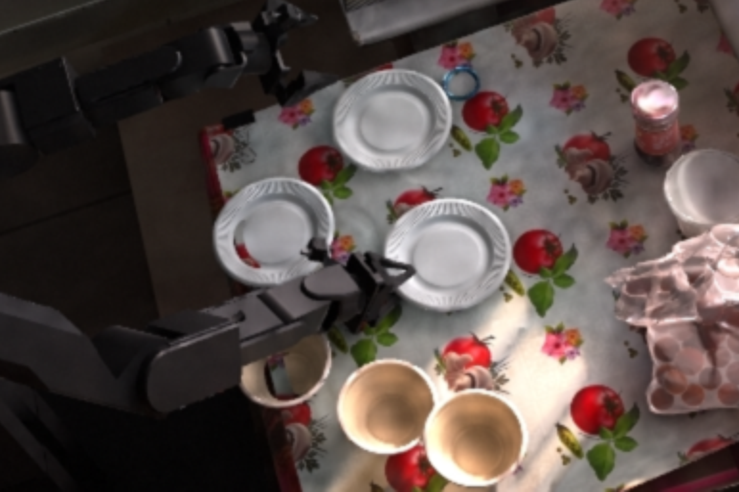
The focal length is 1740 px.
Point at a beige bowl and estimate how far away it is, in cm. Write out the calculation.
Pixel: (464, 431)
Endpoints: (438, 402), (511, 474)
Span in pixels = √((511 - 438)² + (474 - 402)²) = 103 px
Actual span ≈ 13.7 cm
Depth = focal length · actual span / span in pixels = 1740 · 13.7 / 103 = 231.4 cm
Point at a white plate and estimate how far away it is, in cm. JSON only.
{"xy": [464, 253], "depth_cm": 248.1}
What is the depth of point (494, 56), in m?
2.653
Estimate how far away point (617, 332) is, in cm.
237.2
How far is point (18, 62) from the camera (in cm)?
375.0
